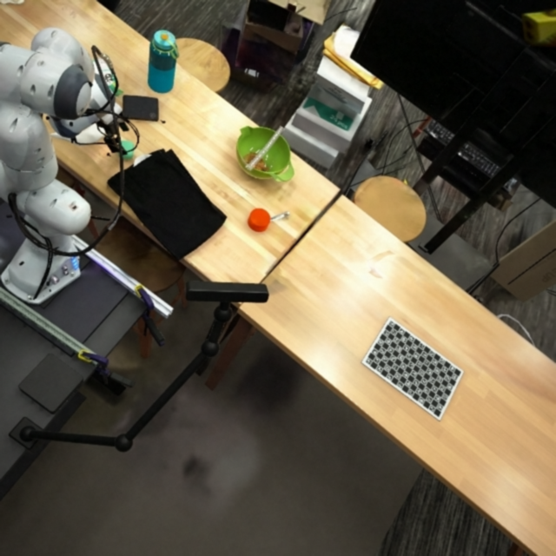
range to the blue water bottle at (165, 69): 6.0 ft
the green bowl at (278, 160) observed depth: 6.3 ft
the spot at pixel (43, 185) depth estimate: 3.9 ft
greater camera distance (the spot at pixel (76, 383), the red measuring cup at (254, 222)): the red measuring cup at (254, 222)
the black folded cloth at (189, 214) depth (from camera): 5.7 ft
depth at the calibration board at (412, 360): 5.7 ft
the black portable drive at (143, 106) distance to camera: 6.2 ft
